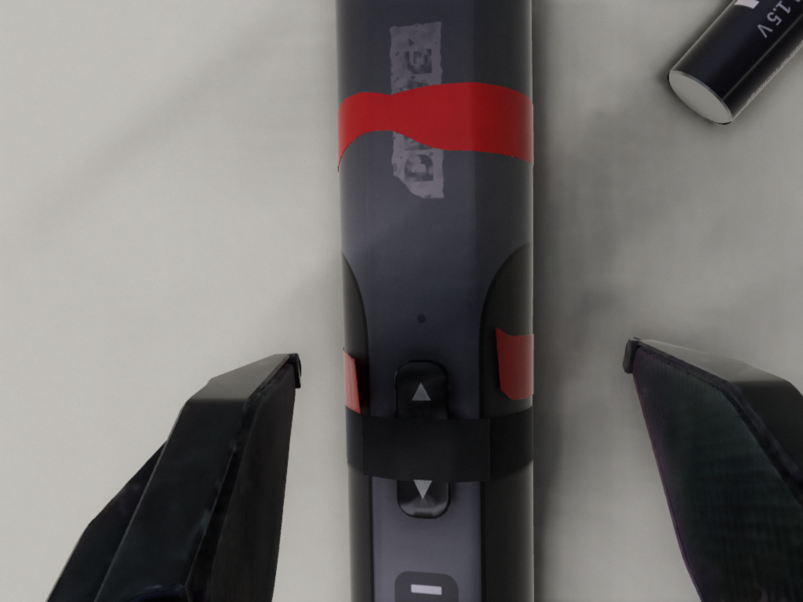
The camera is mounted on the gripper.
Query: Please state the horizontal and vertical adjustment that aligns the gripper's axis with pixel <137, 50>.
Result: 0.067 metres to the left, 0.036 metres up
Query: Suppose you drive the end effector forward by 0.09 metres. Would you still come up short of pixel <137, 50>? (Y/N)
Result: N
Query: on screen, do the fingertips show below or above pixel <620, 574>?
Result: above
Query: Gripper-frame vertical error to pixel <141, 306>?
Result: 0.015 metres down
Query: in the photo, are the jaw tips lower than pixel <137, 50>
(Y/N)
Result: Y
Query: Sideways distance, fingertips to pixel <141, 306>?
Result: 0.068 metres to the left
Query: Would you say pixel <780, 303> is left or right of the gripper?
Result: right
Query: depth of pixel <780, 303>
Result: 0.124 metres
